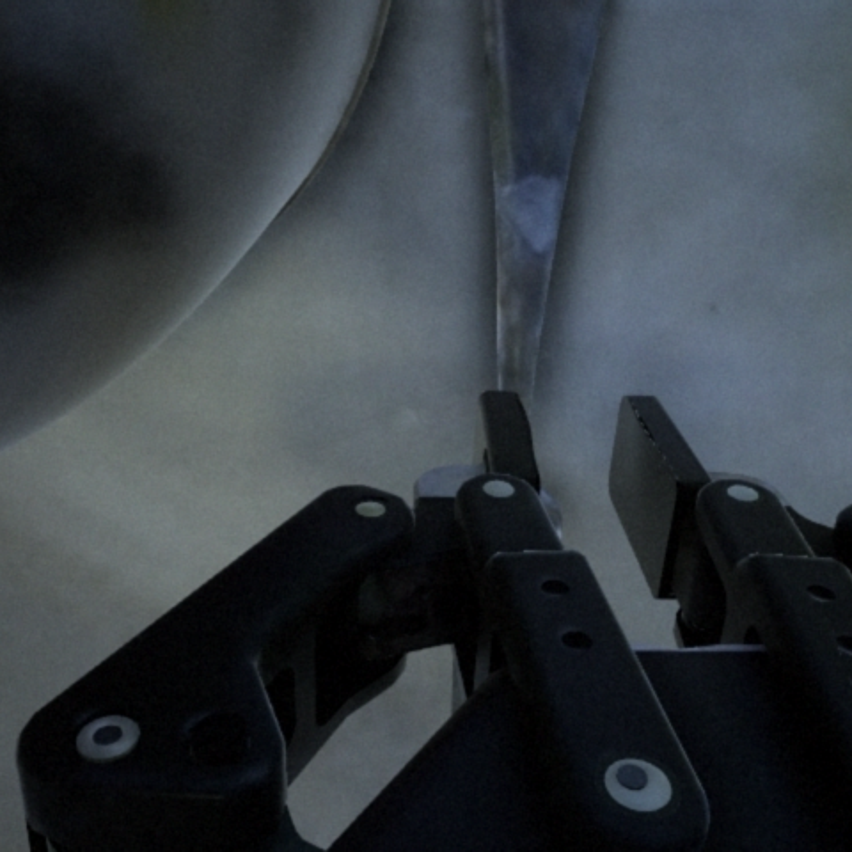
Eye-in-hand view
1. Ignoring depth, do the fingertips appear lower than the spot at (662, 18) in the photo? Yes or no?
Yes
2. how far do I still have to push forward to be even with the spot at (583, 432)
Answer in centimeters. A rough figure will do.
3cm
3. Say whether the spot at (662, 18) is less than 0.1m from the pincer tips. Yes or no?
Yes
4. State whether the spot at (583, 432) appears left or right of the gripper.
Right
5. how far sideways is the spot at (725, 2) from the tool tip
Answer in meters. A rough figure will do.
0.03m right
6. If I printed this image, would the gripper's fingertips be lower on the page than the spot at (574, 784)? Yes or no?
No
